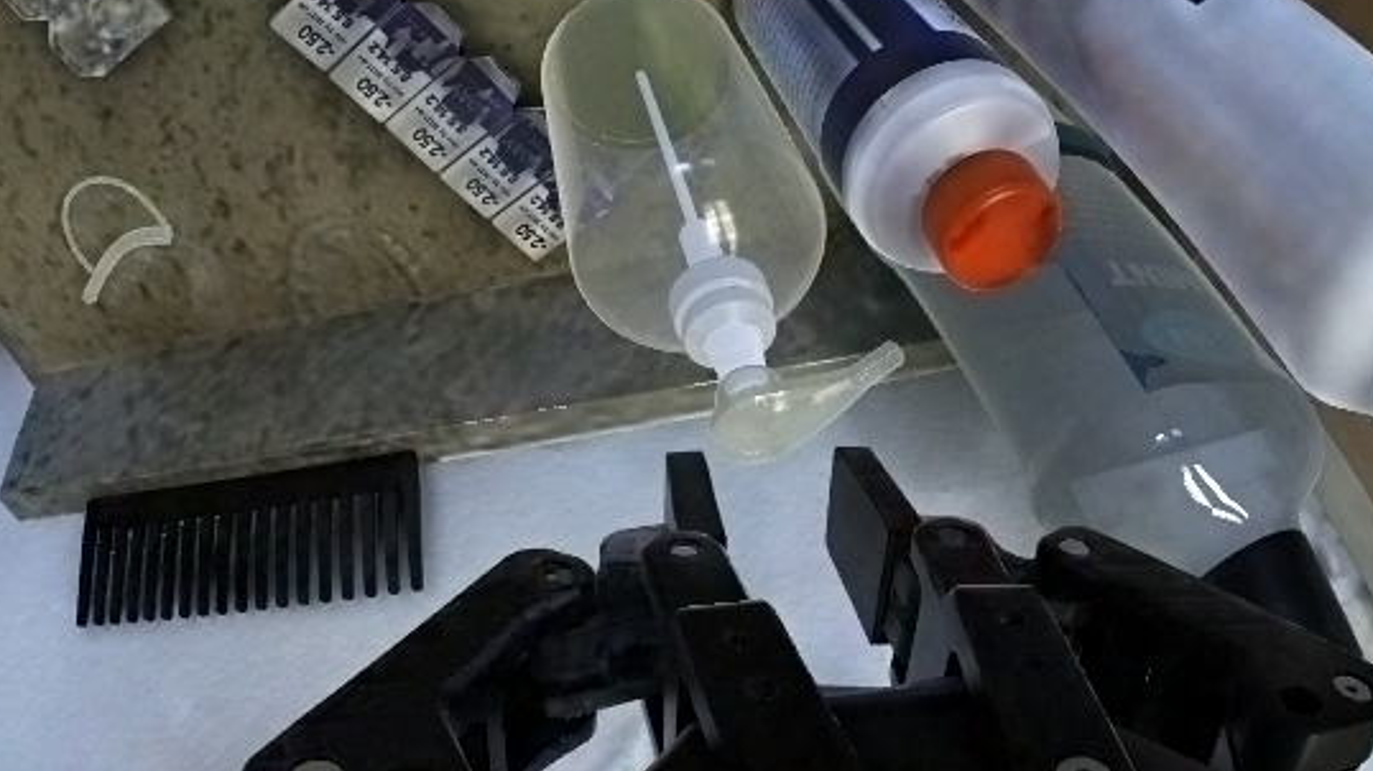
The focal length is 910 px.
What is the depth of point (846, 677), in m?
0.27
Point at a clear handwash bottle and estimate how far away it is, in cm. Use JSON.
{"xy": [692, 192], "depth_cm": 22.0}
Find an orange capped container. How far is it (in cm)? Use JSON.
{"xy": [856, 105], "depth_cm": 22.0}
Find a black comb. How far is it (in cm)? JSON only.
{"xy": [396, 473], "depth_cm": 34.3}
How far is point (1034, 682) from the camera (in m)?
0.08
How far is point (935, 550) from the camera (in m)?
0.12
